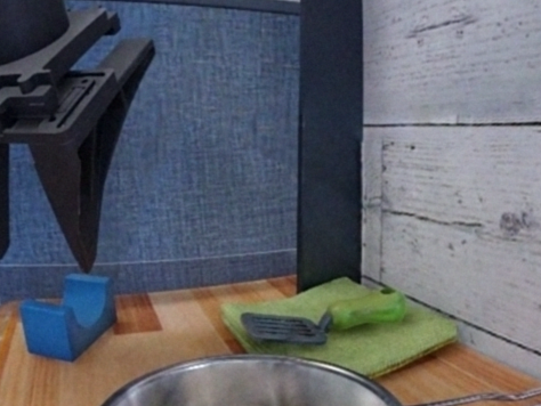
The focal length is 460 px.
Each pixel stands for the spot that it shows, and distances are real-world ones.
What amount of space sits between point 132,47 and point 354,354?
19.2cm

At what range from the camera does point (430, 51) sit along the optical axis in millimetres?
233

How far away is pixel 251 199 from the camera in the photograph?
41.9cm

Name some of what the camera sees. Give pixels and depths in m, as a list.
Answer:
- blue block (71, 338): 0.220 m
- spatula (339, 317): 0.240 m

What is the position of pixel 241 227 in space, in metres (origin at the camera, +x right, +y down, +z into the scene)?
(-0.026, 0.022, 0.419)

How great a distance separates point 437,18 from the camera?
0.223m

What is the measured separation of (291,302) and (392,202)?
0.091 metres

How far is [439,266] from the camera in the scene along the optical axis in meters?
0.245

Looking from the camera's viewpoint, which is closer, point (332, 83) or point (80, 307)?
point (80, 307)

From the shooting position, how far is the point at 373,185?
30.0 cm

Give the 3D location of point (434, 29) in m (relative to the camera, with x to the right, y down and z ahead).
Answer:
(0.089, -0.094, 0.227)

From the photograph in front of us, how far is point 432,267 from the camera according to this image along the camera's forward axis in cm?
25.2

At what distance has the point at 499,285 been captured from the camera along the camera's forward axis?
204 mm

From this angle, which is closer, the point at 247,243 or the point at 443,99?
the point at 443,99

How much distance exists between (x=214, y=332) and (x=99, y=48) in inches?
9.47

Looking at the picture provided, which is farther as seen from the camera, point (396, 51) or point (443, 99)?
point (396, 51)

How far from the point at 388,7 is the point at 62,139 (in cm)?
21.0

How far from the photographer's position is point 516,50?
0.583 ft
